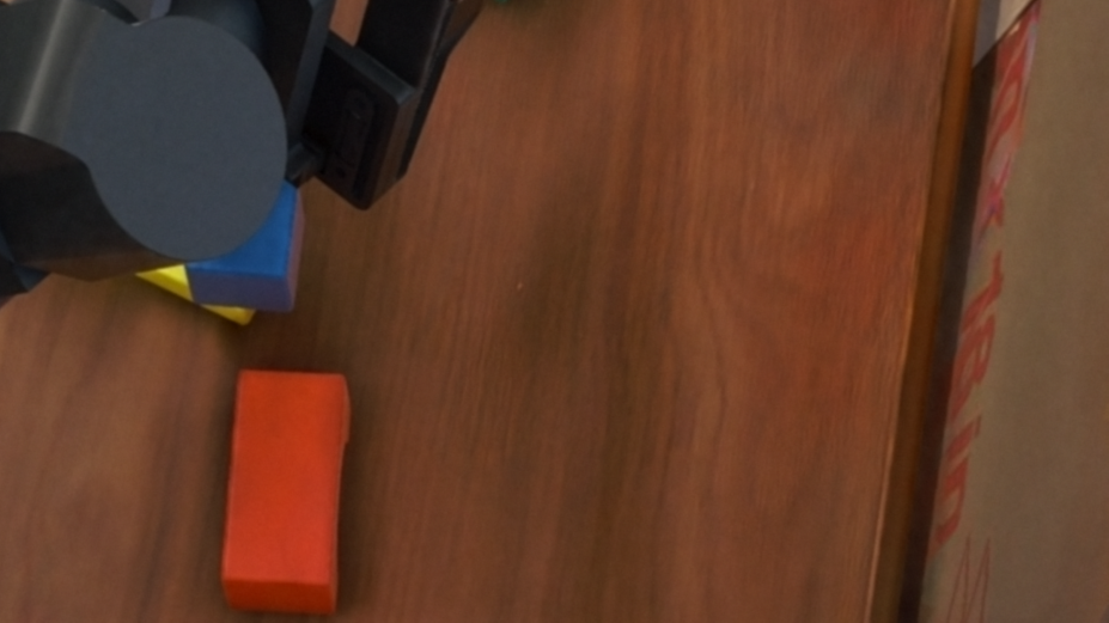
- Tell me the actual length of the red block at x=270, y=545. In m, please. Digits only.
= 0.07
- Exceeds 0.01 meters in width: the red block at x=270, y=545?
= Yes
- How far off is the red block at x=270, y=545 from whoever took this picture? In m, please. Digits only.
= 1.27
